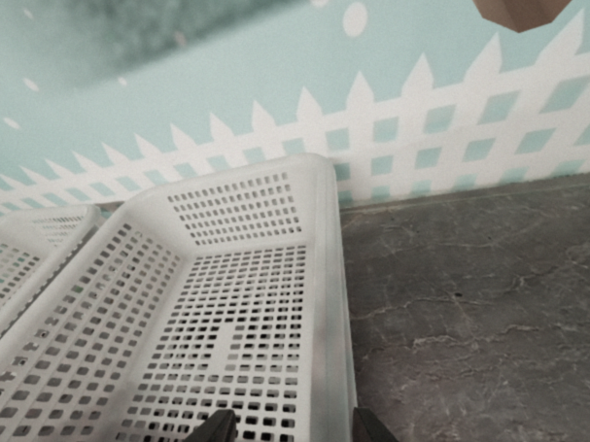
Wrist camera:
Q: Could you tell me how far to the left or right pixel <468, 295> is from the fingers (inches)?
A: Right 6.9 in.
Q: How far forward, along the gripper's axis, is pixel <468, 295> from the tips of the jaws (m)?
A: Approx. 0.146 m.
